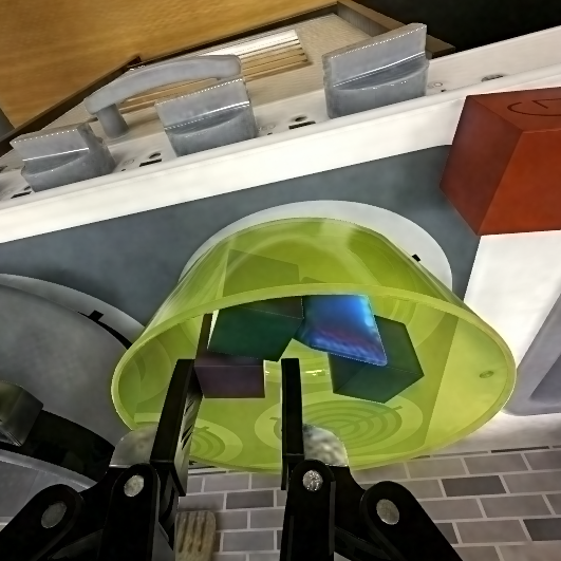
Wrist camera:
how far is it the point at 324,474 to the orange cube seen at 525,137
[metres] Round it. Reply in plain English. Answer: 0.09 metres
Along the viewing direction, how far away is the orange cube seen at 525,137? [metres] Round it. Reply in plain English. Answer: I'd estimate 0.07 metres.
Camera-to-point at 91,146 range? [metres] Round it. Reply in plain English. Answer: Its depth is about 0.14 metres.
How far does the camera sit from the point at 368,377? [metres] Round it. Reply in plain English. Answer: Close to 0.12 metres.
How far does the point at 553,178 lie from the point of view of this shot? [metres] Round it. Reply in plain English. Answer: 0.07 metres or so.
